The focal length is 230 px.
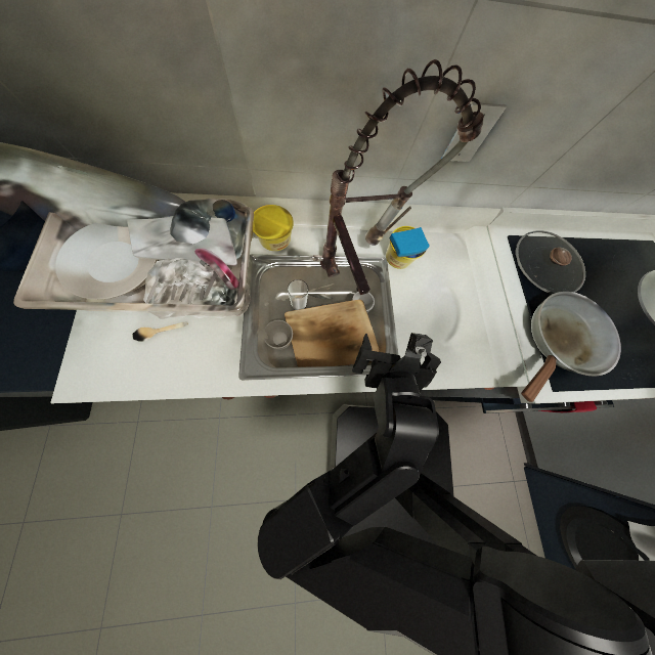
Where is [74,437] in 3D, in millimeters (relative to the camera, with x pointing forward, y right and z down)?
(1269, -1401, 608)

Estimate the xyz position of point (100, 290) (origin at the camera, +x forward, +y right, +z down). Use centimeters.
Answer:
(56.1, -55.4, -9.1)

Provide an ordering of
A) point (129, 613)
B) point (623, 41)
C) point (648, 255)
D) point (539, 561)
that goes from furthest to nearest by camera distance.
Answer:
1. point (129, 613)
2. point (648, 255)
3. point (623, 41)
4. point (539, 561)

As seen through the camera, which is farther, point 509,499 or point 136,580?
point 509,499

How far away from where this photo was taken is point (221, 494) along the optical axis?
126.3cm

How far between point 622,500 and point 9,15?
2253mm

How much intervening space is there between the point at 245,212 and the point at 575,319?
1.055m

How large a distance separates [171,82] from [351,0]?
0.339 m

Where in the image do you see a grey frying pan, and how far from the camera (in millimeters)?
(578, 324), 717 millimeters

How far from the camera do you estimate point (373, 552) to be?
32.5cm

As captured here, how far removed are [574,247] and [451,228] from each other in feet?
1.436

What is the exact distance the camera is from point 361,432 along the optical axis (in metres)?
1.184

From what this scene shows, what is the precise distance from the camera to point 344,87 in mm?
444

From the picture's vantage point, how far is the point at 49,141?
517 mm

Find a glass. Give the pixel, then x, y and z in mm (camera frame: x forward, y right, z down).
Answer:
[300,291], at (833, -98, -132)

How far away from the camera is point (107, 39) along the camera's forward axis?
0.374 m

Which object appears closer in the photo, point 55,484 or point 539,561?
point 539,561

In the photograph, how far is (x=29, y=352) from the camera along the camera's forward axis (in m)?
0.599

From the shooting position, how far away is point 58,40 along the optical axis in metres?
0.373
